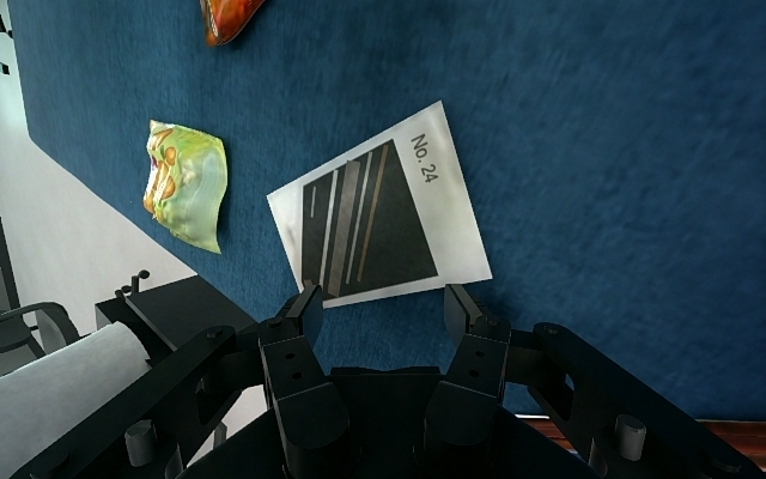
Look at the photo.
With depth held fixed, what translation aligns the gripper with the green snack bag at pixel x=190, y=168? Give it in m. -> 0.145 metres left / 0.067 metres up.
Can you tell which is nearer the fingertips, the white printed card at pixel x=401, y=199 or pixel x=397, y=79? -> The white printed card.
What's the straight-line gap from fingertip to pixel x=135, y=48? Give it in m. -> ~0.318 metres.
Measure how far pixel x=419, y=256 is from the gripper's fingertips. Give it in m. -> ~0.033 metres.
What's the forward offset of the green snack bag at pixel x=190, y=168 from the fingertips along the tool axis? Give it in m. -> ~0.095 metres.
